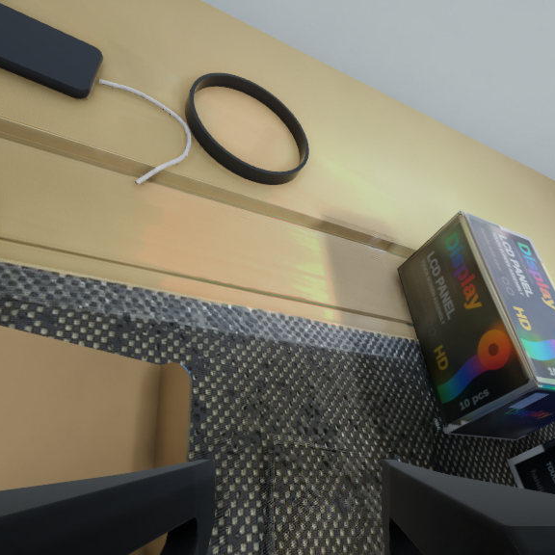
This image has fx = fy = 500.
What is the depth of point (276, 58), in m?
0.674
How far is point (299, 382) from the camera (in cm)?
37.7
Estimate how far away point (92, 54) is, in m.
0.455
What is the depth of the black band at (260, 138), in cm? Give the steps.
True span: about 13.4 cm
Endpoints: (189, 91), (303, 167)
Apparent span = sqrt((303 - 189)^2 + (167 - 91)^2) = 137 px
Depth = focal length * true span / apparent span = 500 * 13.4 / 137 = 48.9 cm
